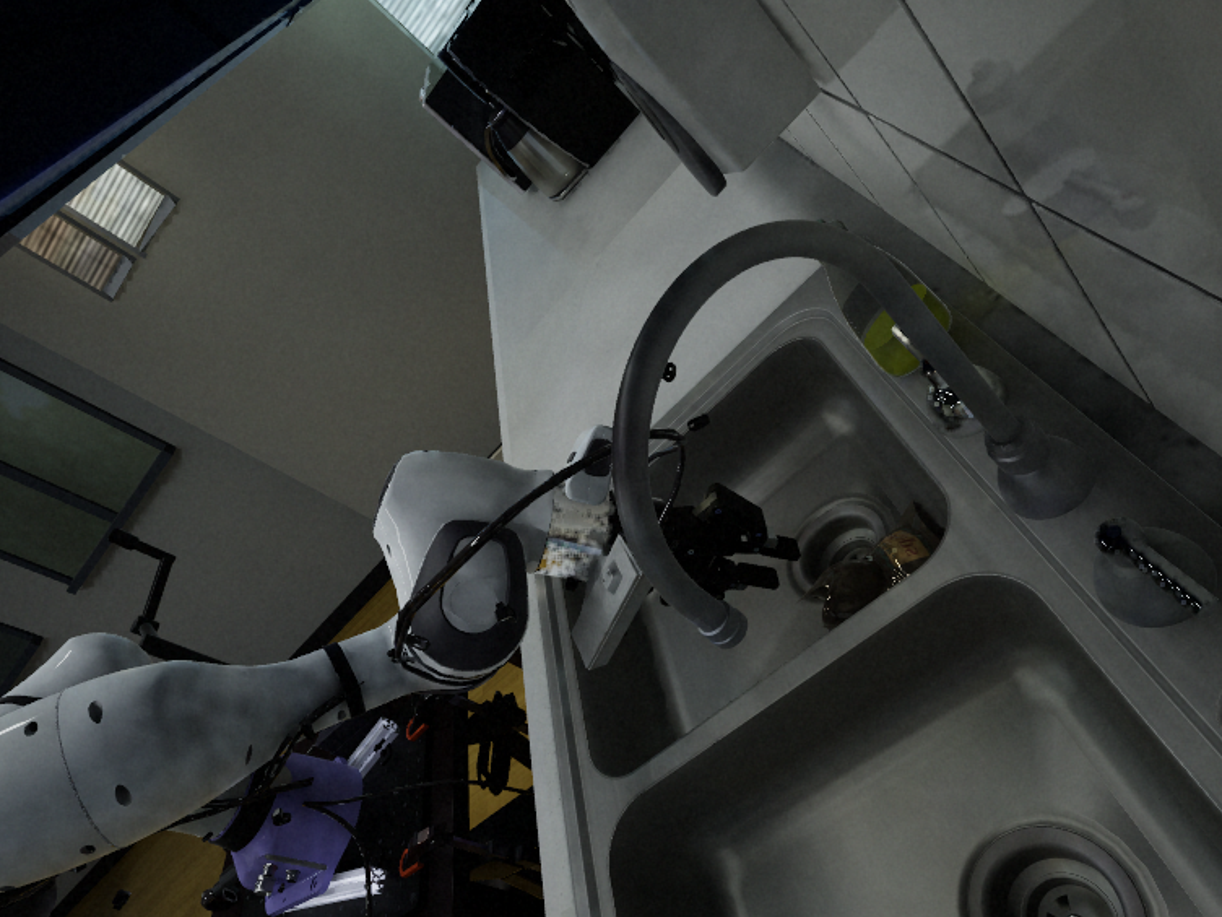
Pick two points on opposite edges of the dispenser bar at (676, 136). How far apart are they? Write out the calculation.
Actual size ≈ 13.4 cm
Edge pixels: (614, 61), (721, 190)
Size in the image = sqrt((721 - 614)^2 + (190 - 61)^2) = 168 px
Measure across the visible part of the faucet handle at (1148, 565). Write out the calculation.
Actual size ≈ 6.8 cm
Edge pixels: (1103, 523), (1203, 617)
Size in the image = sqrt((1203 - 1103)^2 + (617 - 523)^2) = 137 px
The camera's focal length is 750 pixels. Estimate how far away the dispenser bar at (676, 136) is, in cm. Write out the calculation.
Distance from the camera = focal length * actual size / size in the image = 750 * 13.4 / 168 = 59.8 cm
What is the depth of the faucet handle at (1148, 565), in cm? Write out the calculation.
Distance from the camera = focal length * actual size / size in the image = 750 * 6.8 / 137 = 37.2 cm
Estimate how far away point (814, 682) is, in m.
0.61
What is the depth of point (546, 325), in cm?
138.7
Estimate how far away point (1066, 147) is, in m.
0.30
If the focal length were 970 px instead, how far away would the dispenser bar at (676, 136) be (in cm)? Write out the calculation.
Distance from the camera = focal length * actual size / size in the image = 970 * 13.4 / 168 = 77.4 cm
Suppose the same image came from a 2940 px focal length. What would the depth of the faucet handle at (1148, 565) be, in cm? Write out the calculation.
Distance from the camera = focal length * actual size / size in the image = 2940 * 6.8 / 137 = 145.9 cm
